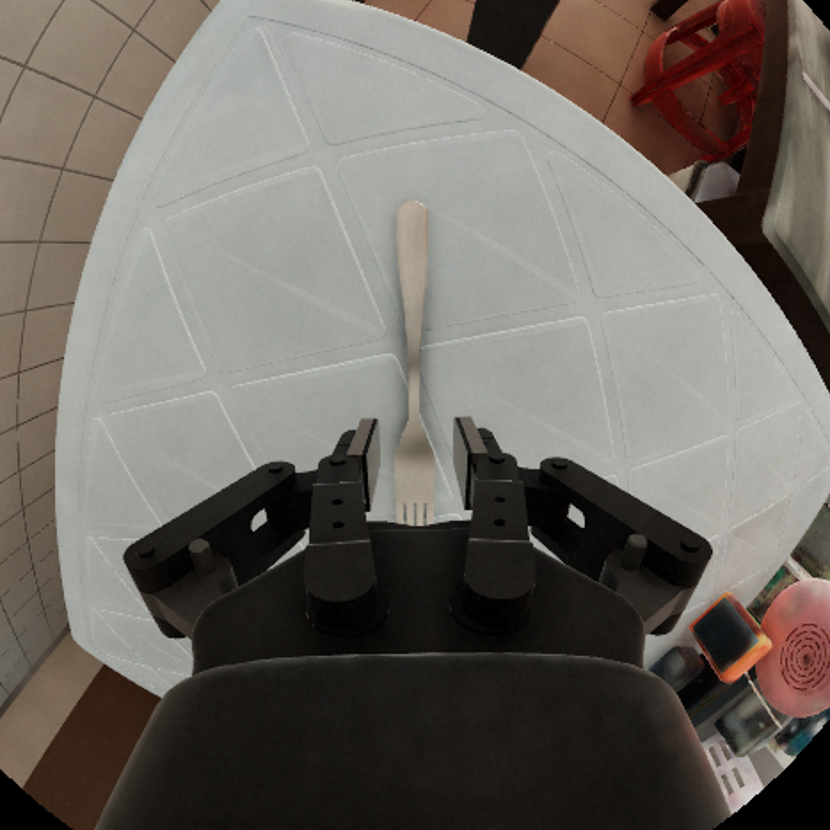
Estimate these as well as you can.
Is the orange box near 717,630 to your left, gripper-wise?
No.
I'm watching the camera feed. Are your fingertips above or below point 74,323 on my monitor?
In the image, the fingertips are below point 74,323.
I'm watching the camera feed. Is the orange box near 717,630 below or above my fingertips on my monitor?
In the 2D image, the orange box near 717,630 is below the fingertips.
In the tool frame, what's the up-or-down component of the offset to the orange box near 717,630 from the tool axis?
In the wrist view, the vertical jog that puts the tool tip in line with the orange box near 717,630 is 263 millimeters down.
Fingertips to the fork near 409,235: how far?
Right now, the fork is 109 millimeters from the gripper tips.
